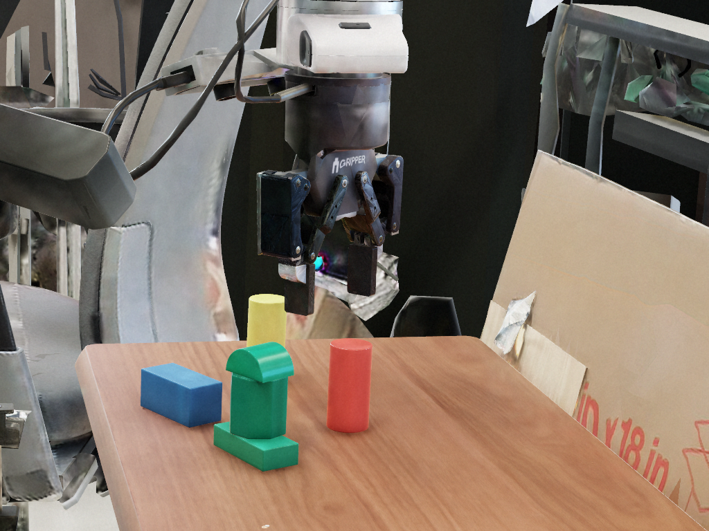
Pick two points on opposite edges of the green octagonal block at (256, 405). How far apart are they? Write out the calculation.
Actual size ≈ 3.7 cm
Endpoints: (229, 405), (286, 407)
Apparent size = √((286 − 229)² + (407 − 405)²) = 57 px
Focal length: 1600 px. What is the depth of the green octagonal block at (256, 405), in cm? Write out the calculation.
Depth = focal length × actual size ÷ apparent size = 1600 × 3.7 ÷ 57 = 103.9 cm
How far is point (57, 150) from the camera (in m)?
0.665
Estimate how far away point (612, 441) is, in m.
1.152
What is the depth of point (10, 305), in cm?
212.5
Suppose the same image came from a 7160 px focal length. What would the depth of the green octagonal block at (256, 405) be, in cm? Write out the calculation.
Depth = focal length × actual size ÷ apparent size = 7160 × 3.7 ÷ 57 = 464.8 cm
